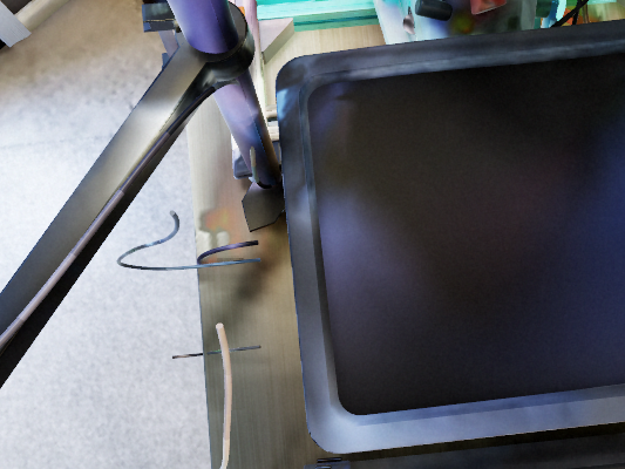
What's the camera depth reading for the blue-grey cord at (174, 232)?
Options: 28.8 cm | 49.1 cm | 16.9 cm
49.1 cm
How far would I have to move to get from the whitish cord at (228, 415) to the spot at pixel (310, 335) in a straight line?
Options: 2.9 cm | 4.7 cm | 7.8 cm | 1.7 cm
7.8 cm
Now find how far the blue-grey cord at (174, 232) is from the spot at pixel (13, 403).
Options: 79.3 cm | 115.1 cm | 54.6 cm
115.1 cm
The spot at pixel (310, 335) vs the spot at pixel (399, 467): is the first one nearer the camera?
Options: Yes | No
Yes
Estimate how far from the lens the whitish cord at (228, 415) is.
Options: 47.9 cm | 31.1 cm
47.9 cm
